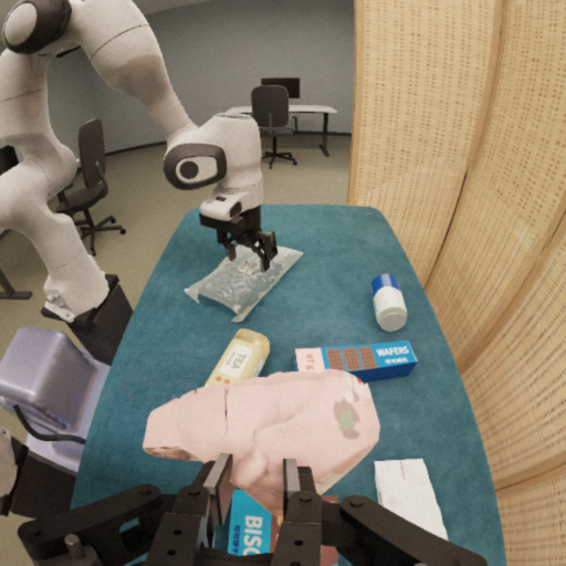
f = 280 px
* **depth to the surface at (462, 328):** 0.92 metres
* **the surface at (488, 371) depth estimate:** 0.73 metres
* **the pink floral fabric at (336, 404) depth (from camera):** 0.13 metres
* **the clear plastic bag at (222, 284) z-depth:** 0.59 metres
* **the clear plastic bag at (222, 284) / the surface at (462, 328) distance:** 0.92 metres
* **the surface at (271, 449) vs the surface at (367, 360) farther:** the surface at (367, 360)
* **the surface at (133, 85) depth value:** 0.31 metres
